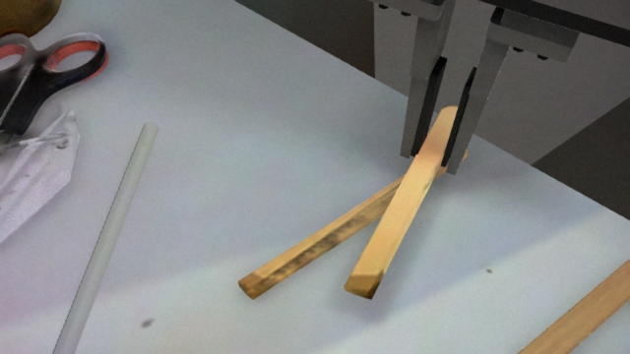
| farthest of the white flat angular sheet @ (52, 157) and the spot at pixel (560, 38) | the white flat angular sheet @ (52, 157) |
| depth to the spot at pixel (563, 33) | 224mm |
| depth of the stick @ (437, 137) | 310mm |
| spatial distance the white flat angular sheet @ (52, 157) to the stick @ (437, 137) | 176mm |
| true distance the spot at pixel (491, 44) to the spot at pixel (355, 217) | 93mm |
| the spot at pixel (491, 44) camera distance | 247mm |
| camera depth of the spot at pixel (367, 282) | 259mm |
